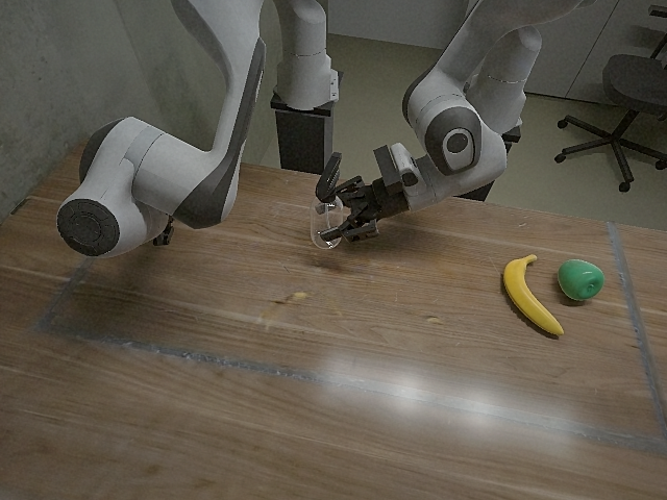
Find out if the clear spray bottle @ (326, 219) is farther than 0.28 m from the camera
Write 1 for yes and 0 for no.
1
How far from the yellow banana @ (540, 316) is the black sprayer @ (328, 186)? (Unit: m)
approx. 0.433 m
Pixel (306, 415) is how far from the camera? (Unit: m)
approx. 0.600 m
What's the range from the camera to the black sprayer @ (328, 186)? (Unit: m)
approx. 0.646 m
